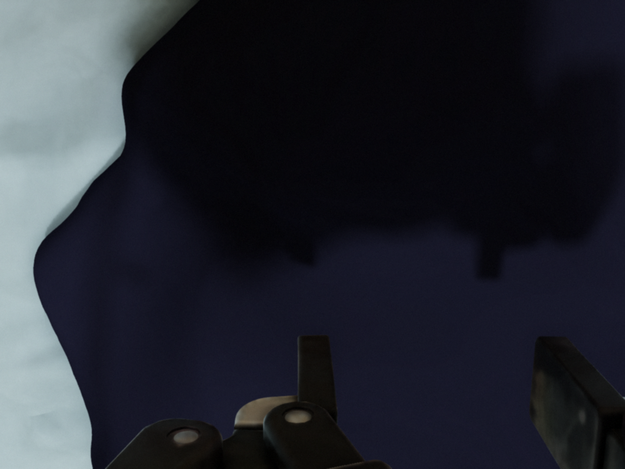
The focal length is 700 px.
The spot at pixel 78,302 has a depth from the camera of 27.2 cm.
The spot at pixel 607,85 sits 21.6 cm from the camera.
The camera's distance to the spot at pixel 590,264 comes out to 21.4 cm.
The straight-line distance between the spot at pixel 577,277 and the spot at pixel 537,22 is 7.9 cm.
The distance from the camera to the spot at pixel 365,136 is 19.8 cm.
